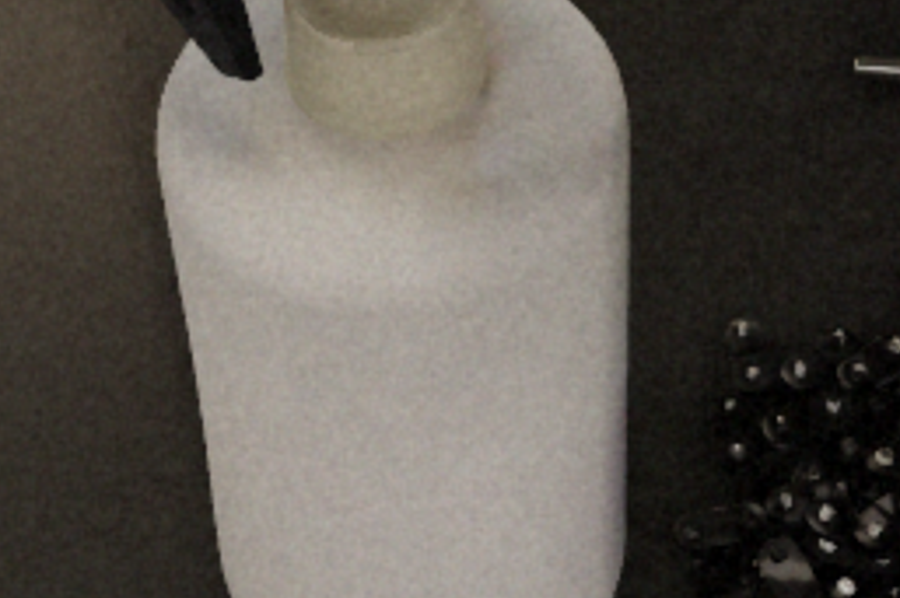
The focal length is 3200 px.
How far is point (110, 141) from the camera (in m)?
0.852
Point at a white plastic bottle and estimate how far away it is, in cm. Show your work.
Pixel: (404, 414)
Endpoints: (193, 352), (626, 317)
Apparent size = sqrt((626 - 193)^2 + (352 - 317)^2) = 434 px
Real size: about 9.0 cm
Depth = focal length * real size / apparent size = 3200 * 9.0 / 434 = 66.4 cm
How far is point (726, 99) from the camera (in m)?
0.842
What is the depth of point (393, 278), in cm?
61.0
